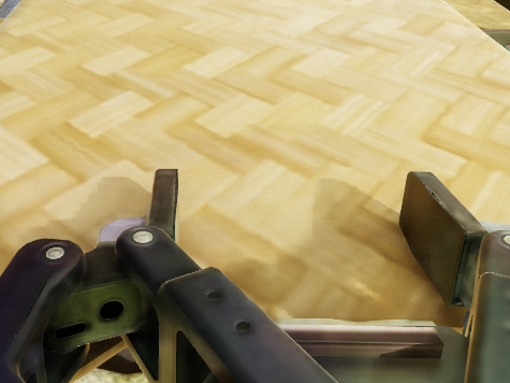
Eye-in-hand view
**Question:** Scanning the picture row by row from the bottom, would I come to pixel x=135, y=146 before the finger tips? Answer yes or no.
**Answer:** No.

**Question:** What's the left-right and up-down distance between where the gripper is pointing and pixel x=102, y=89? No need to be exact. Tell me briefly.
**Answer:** 0.07 m left and 0.01 m up.

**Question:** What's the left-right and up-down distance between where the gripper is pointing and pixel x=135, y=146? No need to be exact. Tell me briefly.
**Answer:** 0.05 m left and 0.00 m up.

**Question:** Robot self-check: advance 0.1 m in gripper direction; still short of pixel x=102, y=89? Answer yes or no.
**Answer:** No

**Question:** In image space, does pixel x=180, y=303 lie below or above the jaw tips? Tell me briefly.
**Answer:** Pixel x=180, y=303 appears below the jaw tips in the picture.

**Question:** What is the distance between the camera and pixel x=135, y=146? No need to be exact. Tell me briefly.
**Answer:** I'd estimate 0.20 m.

